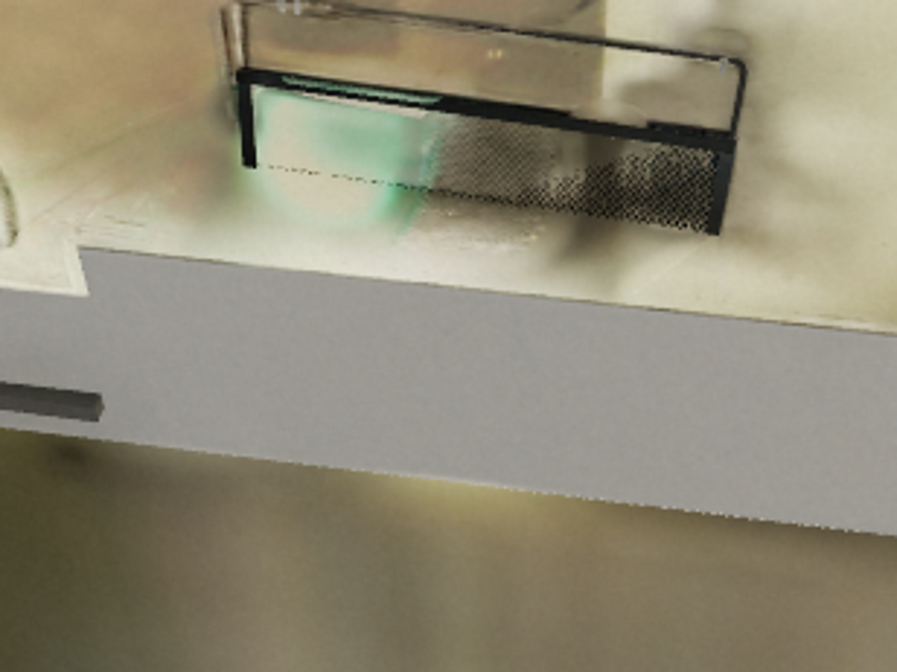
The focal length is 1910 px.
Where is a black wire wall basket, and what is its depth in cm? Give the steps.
Pixel: (444, 106)
Endpoints: (235, 75), (736, 148)
Span in pixels = sqrt((736 - 235)^2 + (148 - 75)^2) = 506 px
Real span ≈ 25.9 cm
Distance = focal length * real span / span in pixels = 1910 * 25.9 / 506 = 97.8 cm
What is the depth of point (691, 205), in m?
1.002
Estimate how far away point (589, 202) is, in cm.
101.4
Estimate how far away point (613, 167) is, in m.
0.992
